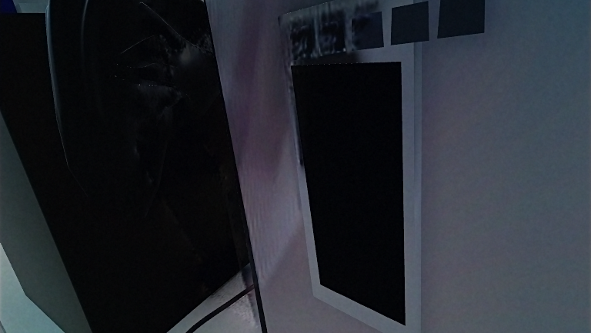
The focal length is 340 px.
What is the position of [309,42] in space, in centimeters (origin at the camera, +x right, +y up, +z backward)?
(1.0, 8.9, -24.2)

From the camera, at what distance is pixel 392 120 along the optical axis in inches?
8.55

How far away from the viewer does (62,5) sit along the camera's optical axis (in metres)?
0.368

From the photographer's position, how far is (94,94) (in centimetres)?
39.1

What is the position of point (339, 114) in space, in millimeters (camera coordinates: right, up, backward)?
(32, 38, -244)

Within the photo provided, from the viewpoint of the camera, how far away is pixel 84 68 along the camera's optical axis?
384mm

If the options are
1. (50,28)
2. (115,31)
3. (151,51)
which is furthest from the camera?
(151,51)

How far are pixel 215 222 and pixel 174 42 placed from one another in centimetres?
31.7

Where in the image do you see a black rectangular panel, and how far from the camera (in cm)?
[373, 258], 26.8 cm

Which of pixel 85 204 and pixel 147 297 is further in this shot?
pixel 147 297

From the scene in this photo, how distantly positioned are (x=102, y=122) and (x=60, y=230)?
0.469 feet

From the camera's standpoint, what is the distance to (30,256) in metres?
0.534

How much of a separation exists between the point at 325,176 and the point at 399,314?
124mm

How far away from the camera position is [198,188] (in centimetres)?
58.4

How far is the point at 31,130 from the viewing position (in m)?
0.380

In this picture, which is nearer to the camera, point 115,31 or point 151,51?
point 115,31

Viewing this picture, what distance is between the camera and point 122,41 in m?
0.425

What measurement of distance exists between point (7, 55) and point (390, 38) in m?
0.397
